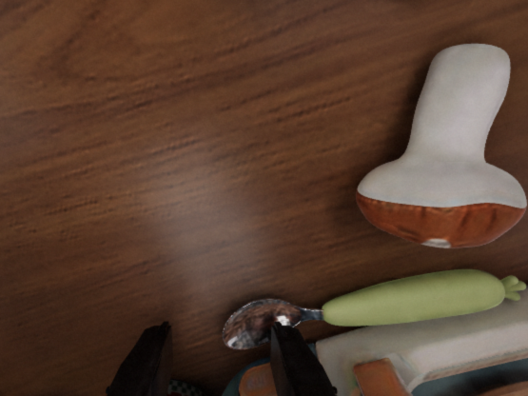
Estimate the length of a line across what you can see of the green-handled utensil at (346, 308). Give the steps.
True span ≈ 14.9 cm
Opposite edges: (223, 328), (522, 281)
Span in the image = √((522 − 223)² + (328 − 281)²) = 303 px
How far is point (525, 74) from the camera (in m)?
0.12
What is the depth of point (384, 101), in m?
0.12
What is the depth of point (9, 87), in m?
0.12
